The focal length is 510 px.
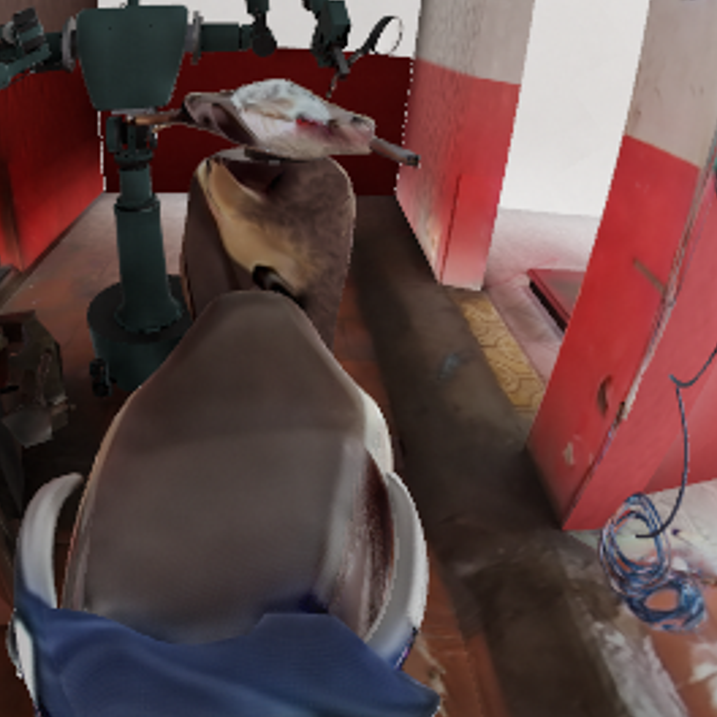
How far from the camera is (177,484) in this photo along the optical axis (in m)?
0.470

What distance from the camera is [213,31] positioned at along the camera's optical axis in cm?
119.6

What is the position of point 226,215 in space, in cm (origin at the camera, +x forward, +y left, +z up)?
(117.4, 32.2, 34.0)

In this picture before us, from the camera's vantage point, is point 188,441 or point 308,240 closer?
point 188,441

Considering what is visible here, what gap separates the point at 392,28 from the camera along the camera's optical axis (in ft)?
3.176

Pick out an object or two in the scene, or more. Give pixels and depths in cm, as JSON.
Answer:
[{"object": "blue cloth", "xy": [256, 699], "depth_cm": 25.7}]

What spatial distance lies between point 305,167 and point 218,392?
63.4cm

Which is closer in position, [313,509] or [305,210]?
[313,509]

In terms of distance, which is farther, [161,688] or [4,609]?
[4,609]

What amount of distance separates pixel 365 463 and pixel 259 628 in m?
0.257

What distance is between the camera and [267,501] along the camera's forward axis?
1.455 ft

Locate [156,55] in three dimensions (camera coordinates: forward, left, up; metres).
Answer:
(1.152, 0.572, 0.815)

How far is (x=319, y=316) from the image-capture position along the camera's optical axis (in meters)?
1.386

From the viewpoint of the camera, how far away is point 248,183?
41.89 inches

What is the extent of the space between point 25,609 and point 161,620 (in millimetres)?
110

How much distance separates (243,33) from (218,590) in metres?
1.430

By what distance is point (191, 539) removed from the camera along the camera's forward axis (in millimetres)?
393

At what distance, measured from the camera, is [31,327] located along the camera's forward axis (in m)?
1.414
